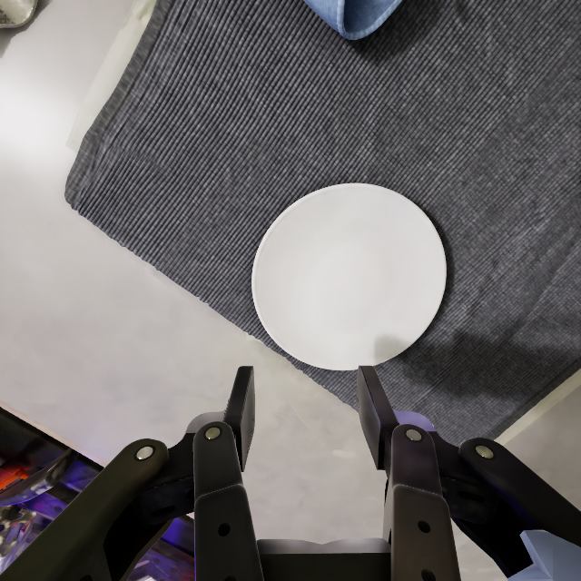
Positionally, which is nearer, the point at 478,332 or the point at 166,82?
the point at 166,82

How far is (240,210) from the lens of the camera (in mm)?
210

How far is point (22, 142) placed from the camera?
198mm

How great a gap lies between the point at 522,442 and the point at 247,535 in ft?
1.072

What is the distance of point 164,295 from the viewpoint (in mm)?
232

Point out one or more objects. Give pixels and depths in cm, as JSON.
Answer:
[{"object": "white plate", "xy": [370, 241], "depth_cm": 21.1}]

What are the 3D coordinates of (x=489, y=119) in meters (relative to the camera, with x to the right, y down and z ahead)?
(0.130, -0.112, 0.192)

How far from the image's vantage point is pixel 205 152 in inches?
7.83

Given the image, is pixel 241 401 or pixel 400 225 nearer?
pixel 241 401

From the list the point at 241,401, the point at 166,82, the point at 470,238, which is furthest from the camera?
the point at 470,238

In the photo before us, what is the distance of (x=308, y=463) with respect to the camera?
0.284 m

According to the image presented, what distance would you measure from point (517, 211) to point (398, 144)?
3.93 inches

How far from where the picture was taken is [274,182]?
205mm

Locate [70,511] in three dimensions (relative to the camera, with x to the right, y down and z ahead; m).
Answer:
(-0.052, 0.052, 0.069)

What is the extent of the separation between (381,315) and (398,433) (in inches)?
5.67

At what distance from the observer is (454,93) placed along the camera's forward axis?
0.188 m

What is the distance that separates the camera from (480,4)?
0.174 m

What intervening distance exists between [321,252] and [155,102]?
0.479 ft
